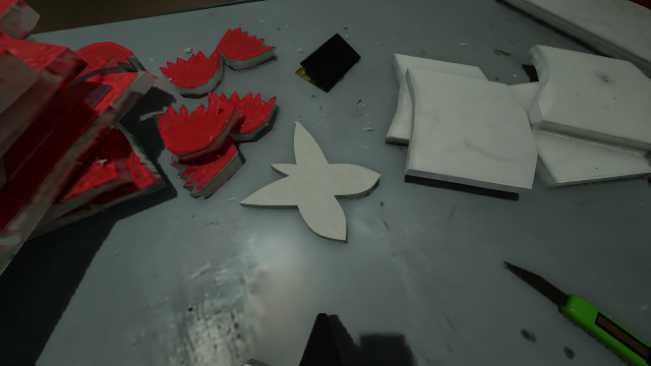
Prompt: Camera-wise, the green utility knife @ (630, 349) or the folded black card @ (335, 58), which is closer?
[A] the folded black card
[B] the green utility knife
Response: [B]

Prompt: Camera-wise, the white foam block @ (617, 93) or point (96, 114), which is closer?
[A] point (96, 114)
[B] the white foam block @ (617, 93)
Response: [A]

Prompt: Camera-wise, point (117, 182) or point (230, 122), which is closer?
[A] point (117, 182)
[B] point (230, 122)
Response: [A]

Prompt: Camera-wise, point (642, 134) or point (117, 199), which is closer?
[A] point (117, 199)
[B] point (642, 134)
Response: [A]

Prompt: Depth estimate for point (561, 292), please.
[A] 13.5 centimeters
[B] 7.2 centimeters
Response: [A]

